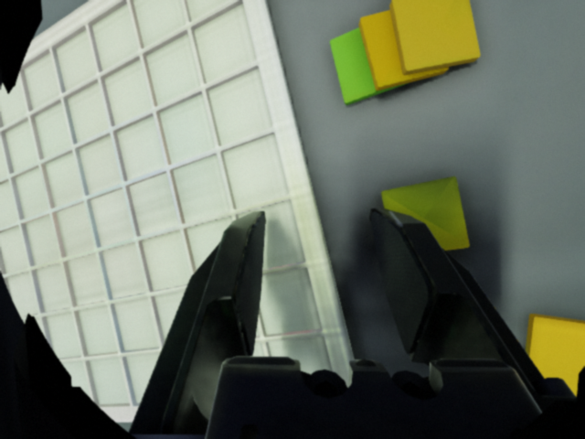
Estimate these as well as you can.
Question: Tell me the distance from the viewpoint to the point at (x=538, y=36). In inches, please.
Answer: 3.7 inches.

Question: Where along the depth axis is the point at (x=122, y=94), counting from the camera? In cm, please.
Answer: 14.6 centimeters.

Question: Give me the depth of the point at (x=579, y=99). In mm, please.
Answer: 91 millimeters.

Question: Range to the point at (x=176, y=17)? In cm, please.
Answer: 13.3 centimeters.

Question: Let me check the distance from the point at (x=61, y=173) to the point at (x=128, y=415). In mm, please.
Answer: 145 millimeters.

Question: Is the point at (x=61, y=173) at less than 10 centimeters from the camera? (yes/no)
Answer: No.

